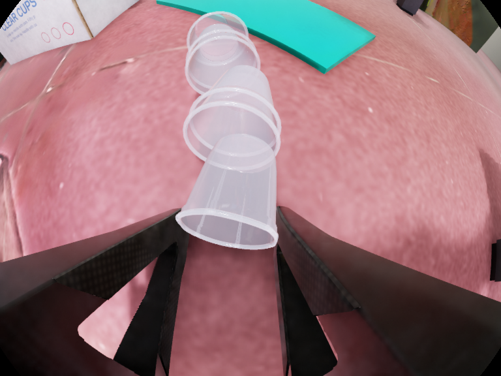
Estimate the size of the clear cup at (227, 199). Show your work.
Real size ≈ 4.6 cm
Edge pixels: (227, 135), (227, 246)
Size in the image = 246 - 135 = 111 px
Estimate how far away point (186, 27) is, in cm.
14.5
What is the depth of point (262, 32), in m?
0.13
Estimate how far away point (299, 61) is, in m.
0.13
